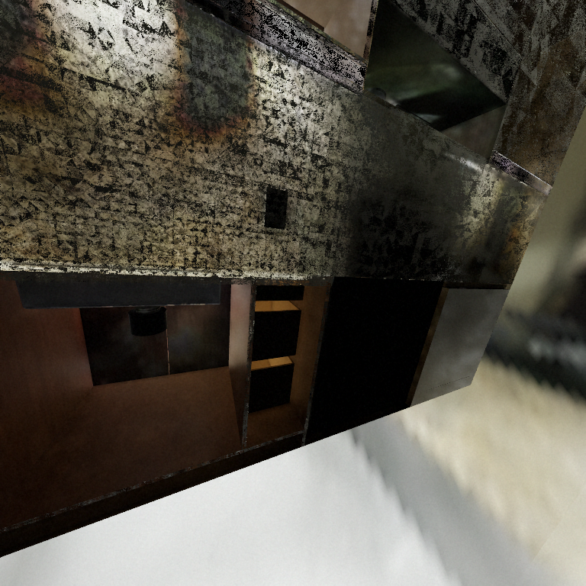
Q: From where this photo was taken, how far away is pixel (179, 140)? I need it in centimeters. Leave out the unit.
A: 47.1
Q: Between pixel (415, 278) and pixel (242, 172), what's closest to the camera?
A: pixel (242, 172)
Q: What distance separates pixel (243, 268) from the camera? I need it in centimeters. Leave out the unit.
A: 61.7
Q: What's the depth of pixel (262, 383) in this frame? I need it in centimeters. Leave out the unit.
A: 94.0
